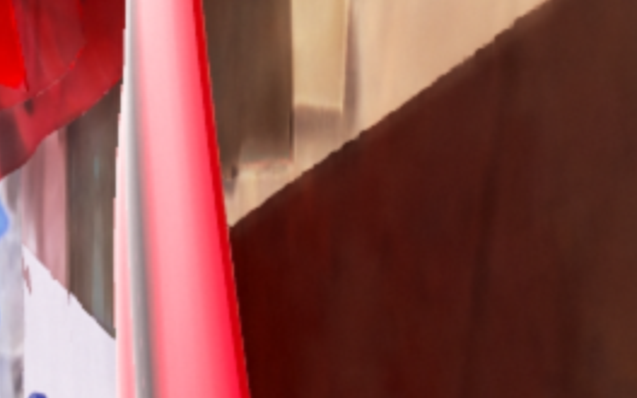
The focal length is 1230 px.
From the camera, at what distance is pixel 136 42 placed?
12.7 centimetres

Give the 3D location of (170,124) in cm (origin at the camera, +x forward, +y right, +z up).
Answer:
(10.2, -1.2, 0.6)

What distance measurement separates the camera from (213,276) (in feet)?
0.281

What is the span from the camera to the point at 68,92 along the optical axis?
0.329m

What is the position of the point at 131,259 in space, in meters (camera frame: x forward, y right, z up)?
(0.125, -0.019, -0.006)

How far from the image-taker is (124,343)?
0.132 meters

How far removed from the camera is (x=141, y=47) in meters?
0.124

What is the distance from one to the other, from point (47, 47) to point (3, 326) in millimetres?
205

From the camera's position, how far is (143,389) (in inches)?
4.63

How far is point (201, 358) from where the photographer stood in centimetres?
9.0

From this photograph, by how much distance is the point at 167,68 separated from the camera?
103 millimetres

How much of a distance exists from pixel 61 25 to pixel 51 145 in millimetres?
130

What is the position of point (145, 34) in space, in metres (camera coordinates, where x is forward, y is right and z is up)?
(0.119, -0.017, 0.016)

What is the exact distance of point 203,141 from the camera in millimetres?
89
